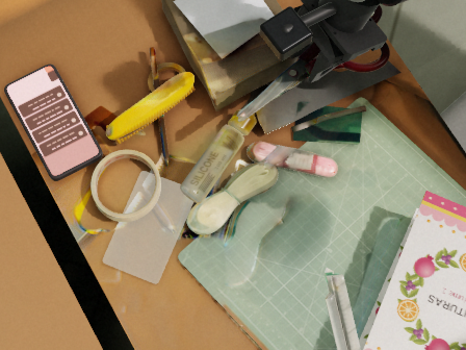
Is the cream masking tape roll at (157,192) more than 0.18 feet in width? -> Yes
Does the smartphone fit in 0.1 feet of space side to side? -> No
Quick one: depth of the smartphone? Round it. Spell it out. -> Five feet
